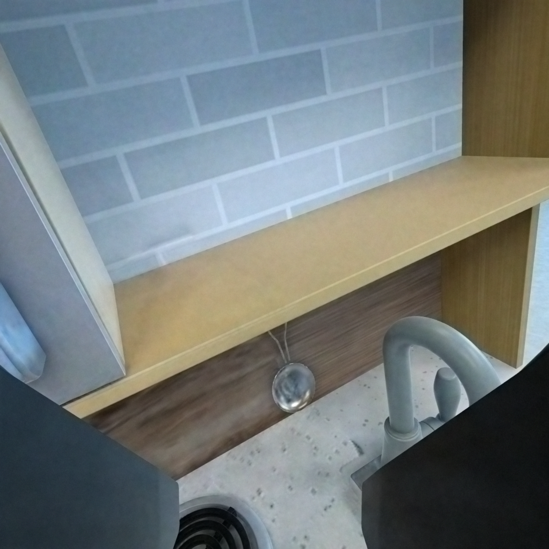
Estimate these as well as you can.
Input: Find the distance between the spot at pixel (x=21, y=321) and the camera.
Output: 5.1 inches.
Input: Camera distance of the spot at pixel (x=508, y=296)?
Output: 15.3 inches.
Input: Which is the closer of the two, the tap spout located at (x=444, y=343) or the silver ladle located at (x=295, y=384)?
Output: The tap spout.
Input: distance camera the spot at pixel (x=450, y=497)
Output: 1.7 inches.
